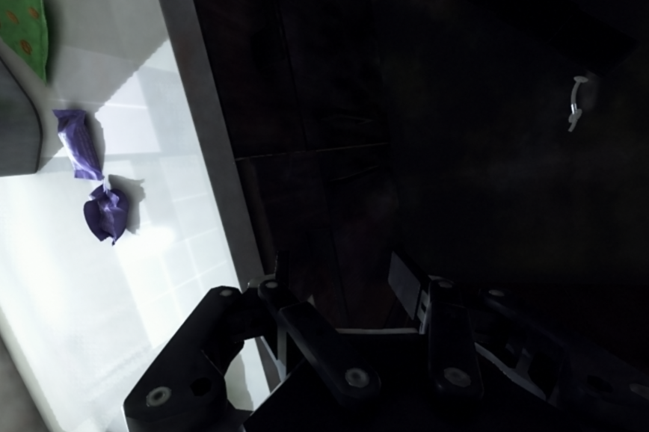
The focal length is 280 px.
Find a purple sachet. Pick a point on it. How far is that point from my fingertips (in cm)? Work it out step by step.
Where the fingertips would meet: at (339, 262), depth ≈ 17.2 cm
Purple sachet: at (108, 220), depth ≈ 31.6 cm
Forward = object depth - fingertip depth = 31.6 - 17.2 = 14.4 cm
Right of the fingertips ≈ -23.7 cm
Down from the fingertips ≈ -3.4 cm
Distance = sqrt(forward^2 + right^2 + down^2) = sqrt(14.4^2 + (-23.7)^2 + (-3.4)^2) = 27.9 cm
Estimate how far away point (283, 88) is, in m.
0.364
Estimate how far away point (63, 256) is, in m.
0.444
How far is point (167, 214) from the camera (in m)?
0.287
